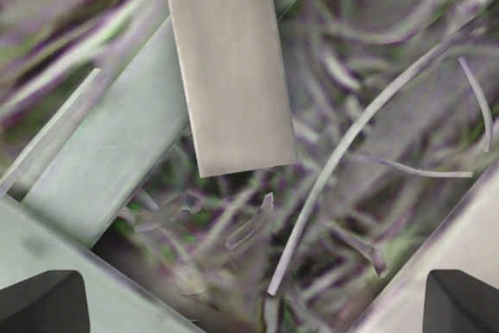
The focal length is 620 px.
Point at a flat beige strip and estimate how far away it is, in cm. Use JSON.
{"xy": [215, 15], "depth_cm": 13.7}
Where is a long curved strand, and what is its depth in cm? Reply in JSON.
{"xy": [331, 164], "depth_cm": 17.1}
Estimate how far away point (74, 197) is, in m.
0.157
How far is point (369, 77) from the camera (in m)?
0.172
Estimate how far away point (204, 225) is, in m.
0.171
